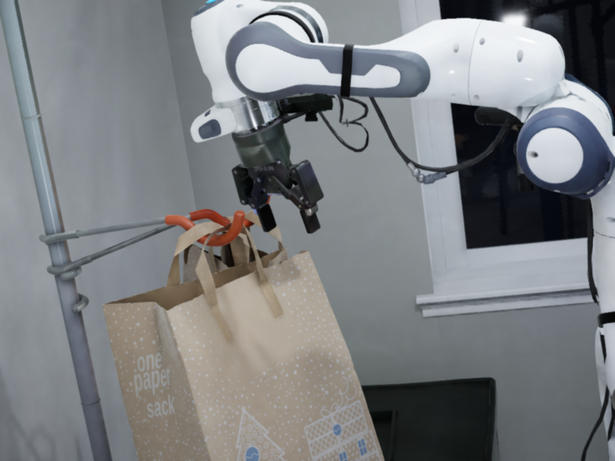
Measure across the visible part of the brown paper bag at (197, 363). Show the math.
Physical span ≈ 32.4 cm
Edges: (119, 382), (340, 330)
Apparent span = √((340 − 119)² + (382 − 330)²) = 227 px
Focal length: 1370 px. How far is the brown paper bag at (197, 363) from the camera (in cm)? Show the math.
Distance from the camera = focal length × physical span / apparent span = 1370 × 32.4 / 227 = 195.5 cm
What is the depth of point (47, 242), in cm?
201.4
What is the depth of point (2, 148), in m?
2.24
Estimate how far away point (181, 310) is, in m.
1.78
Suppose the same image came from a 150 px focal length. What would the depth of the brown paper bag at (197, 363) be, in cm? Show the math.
Distance from the camera = focal length × physical span / apparent span = 150 × 32.4 / 227 = 21.4 cm
